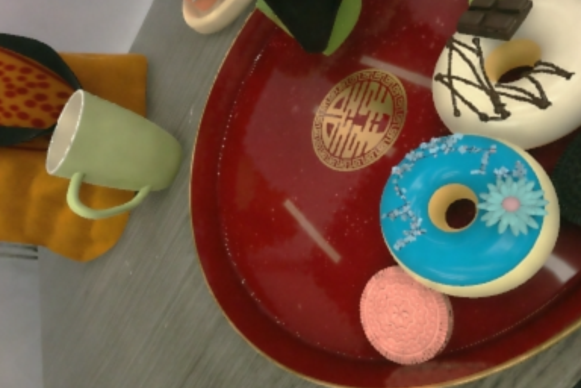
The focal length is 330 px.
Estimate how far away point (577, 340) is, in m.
0.124
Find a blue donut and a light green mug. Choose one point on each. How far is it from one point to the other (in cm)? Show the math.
Blue donut: at (492, 168), depth ≈ 12.3 cm
Light green mug: at (108, 146), depth ≈ 29.2 cm
Gap in the image plane ≈ 25.0 cm
Depth gap = 29.2 - 12.3 = 16.9 cm
Distance = √(gap in the image plane² + depth gap²) = √(25.0² + 16.9²) = 30.2 cm
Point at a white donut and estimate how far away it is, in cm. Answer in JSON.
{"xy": [489, 31], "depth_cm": 13.5}
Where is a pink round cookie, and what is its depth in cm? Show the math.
Position in the image: (392, 328)
Opposite edges: (363, 293), (446, 343)
Size in the image = √((446 - 363)² + (343 - 293)²) = 97 px
True size ≈ 4.3 cm
Distance = focal length · true size / size in the image = 330 · 4.3 / 97 = 14.6 cm
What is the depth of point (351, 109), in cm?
21.7
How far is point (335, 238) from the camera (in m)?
0.200
